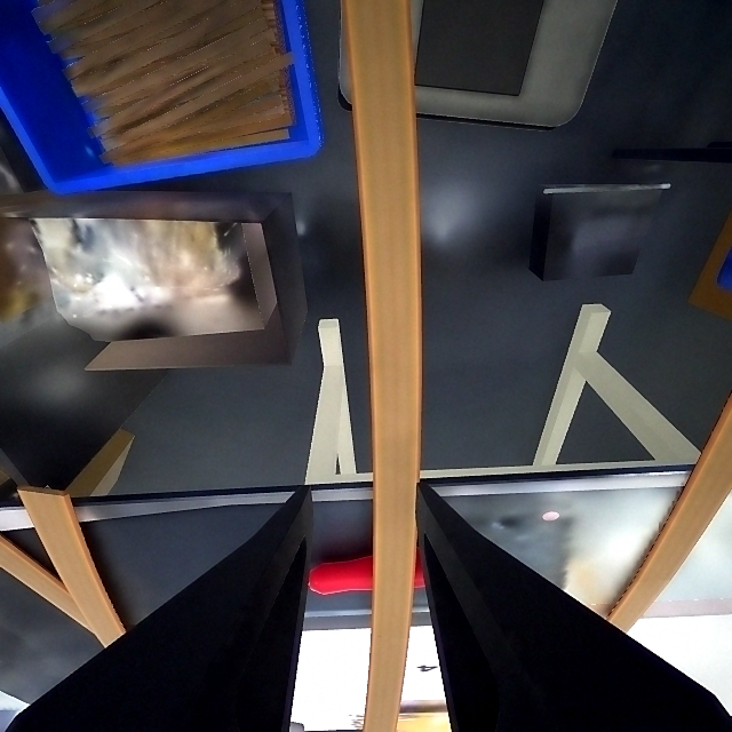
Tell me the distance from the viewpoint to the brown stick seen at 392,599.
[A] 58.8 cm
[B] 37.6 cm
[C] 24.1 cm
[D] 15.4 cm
D

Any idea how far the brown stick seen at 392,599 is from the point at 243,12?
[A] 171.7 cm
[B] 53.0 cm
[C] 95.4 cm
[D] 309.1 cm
C

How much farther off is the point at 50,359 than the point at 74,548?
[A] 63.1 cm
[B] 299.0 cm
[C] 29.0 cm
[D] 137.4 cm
A

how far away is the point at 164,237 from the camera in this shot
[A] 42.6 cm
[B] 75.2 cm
B

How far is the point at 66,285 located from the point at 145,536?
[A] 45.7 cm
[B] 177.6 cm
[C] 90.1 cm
C

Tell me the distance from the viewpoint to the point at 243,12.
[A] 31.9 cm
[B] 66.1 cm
B

